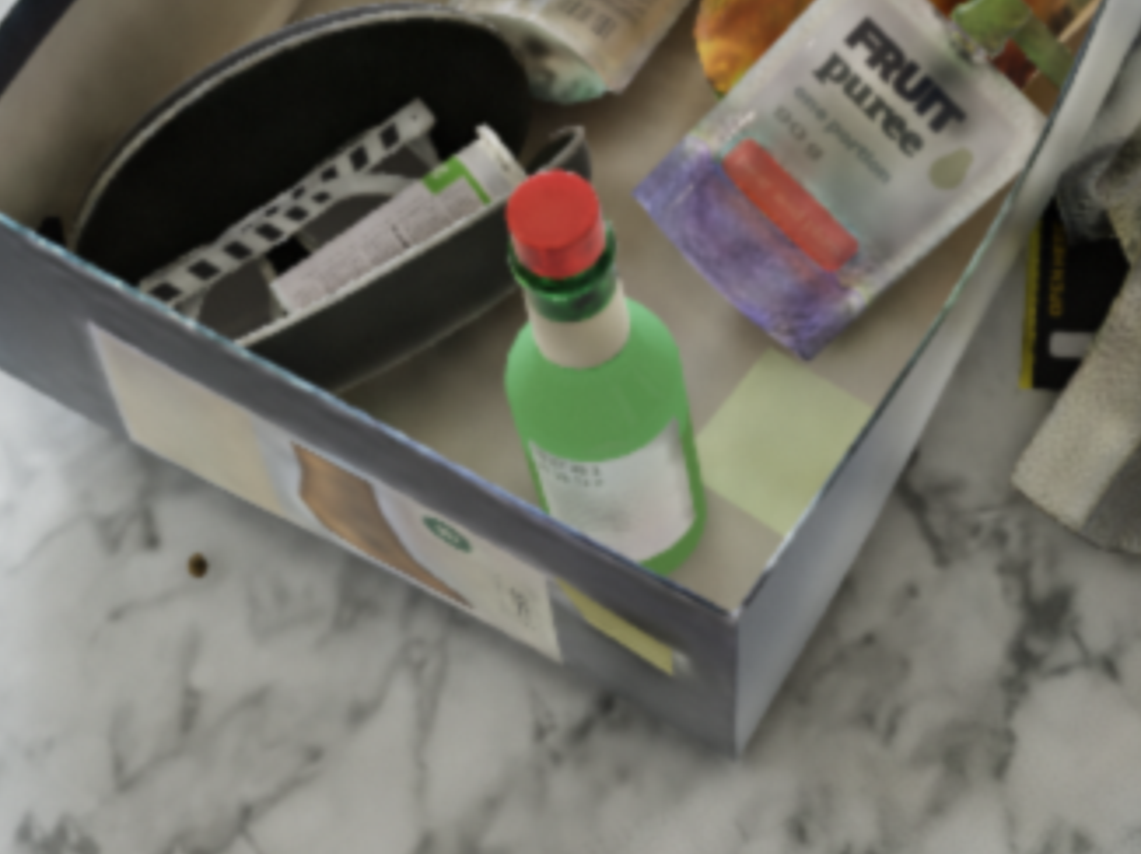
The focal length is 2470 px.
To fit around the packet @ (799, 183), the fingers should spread 4.2in.
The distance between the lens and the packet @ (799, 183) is 29.4in.
